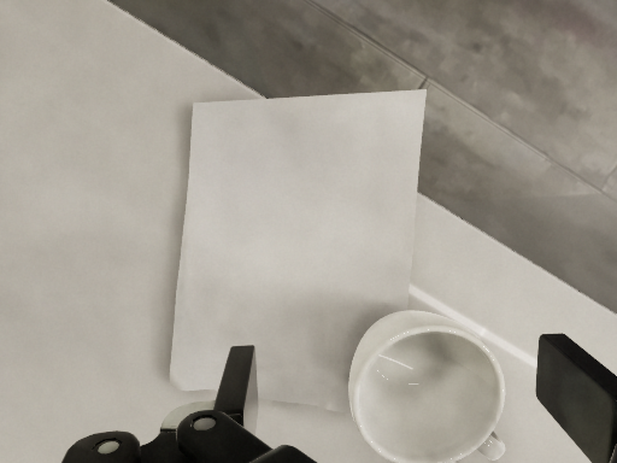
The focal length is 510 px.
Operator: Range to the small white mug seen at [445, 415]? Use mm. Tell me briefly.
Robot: It's roughly 235 mm from the lens.
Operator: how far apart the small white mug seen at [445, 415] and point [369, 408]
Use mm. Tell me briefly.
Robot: About 36 mm.
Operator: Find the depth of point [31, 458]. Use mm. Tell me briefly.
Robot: Depth: 257 mm.
